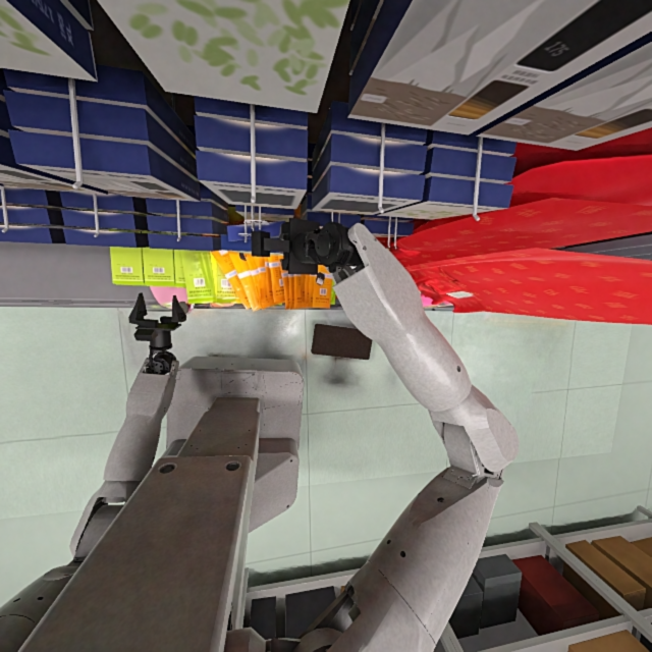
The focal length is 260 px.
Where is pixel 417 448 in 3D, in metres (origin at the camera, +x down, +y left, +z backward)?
(0.687, -0.511, -1.467)

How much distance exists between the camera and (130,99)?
0.920 feet

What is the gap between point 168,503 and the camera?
1.381ft

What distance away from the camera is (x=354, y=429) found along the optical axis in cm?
138.3

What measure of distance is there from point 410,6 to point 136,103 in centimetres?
30.1

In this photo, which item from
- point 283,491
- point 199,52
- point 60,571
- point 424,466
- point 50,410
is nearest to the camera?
point 199,52

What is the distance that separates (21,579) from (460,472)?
198.8 cm

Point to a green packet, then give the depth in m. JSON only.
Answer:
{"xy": [223, 286], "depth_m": 0.907}

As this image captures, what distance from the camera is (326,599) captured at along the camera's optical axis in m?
1.290

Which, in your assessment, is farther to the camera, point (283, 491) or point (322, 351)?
point (322, 351)

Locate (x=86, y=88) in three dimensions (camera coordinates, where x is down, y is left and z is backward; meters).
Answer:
(-0.247, 0.249, -0.272)

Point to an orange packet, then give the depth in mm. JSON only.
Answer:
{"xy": [265, 304], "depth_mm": 930}

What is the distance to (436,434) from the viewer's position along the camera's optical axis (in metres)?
1.477

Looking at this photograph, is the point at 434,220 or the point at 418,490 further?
the point at 418,490

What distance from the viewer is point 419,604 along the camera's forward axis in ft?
1.089

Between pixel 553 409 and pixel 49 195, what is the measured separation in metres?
2.348

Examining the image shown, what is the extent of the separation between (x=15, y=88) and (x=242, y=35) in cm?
29.5

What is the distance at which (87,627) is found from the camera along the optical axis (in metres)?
0.265

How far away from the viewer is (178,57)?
6.86 inches
